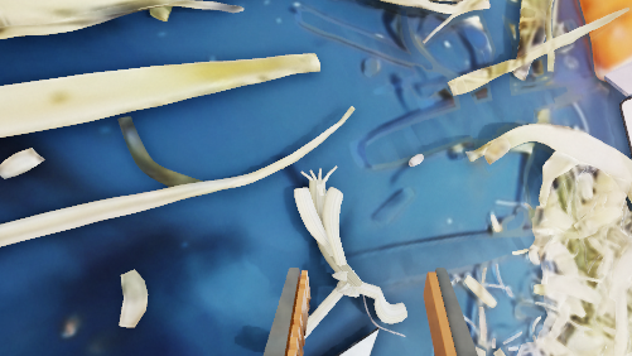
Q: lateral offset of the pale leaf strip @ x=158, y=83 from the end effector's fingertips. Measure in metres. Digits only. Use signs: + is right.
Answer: -0.099
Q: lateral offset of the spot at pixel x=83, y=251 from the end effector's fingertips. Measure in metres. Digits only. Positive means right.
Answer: -0.125
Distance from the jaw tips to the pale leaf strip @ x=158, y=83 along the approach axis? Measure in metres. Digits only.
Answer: 0.076
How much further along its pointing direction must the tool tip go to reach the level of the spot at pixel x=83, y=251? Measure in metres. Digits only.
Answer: 0.021
